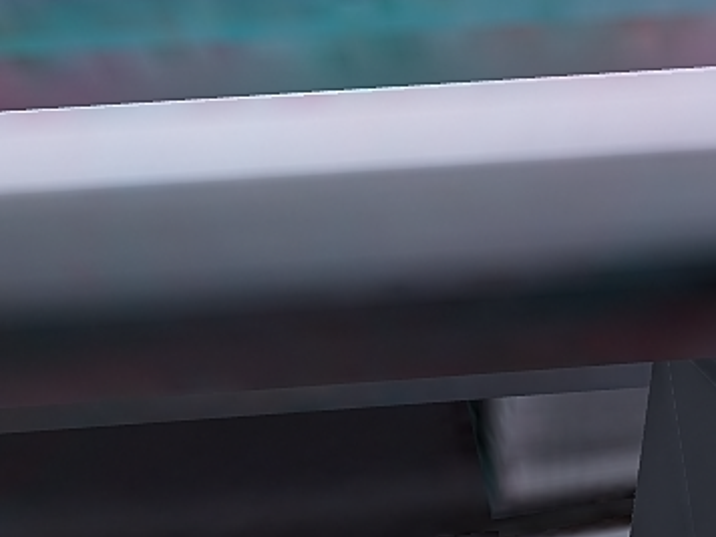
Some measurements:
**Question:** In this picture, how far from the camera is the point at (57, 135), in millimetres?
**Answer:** 51

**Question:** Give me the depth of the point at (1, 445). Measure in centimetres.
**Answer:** 15.6

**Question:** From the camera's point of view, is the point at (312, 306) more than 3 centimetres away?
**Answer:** yes

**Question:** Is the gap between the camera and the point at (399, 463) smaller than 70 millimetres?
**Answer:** no

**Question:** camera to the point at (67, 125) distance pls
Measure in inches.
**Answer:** 2.0

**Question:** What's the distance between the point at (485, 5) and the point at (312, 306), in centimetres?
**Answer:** 2.3

